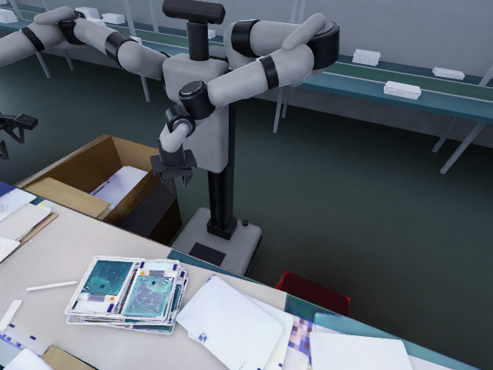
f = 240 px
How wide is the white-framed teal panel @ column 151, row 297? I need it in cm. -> 16.3 centimetres
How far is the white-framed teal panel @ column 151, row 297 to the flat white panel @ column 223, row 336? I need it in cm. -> 20.9 centimetres
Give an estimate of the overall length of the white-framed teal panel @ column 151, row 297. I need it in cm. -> 24.9 centimetres
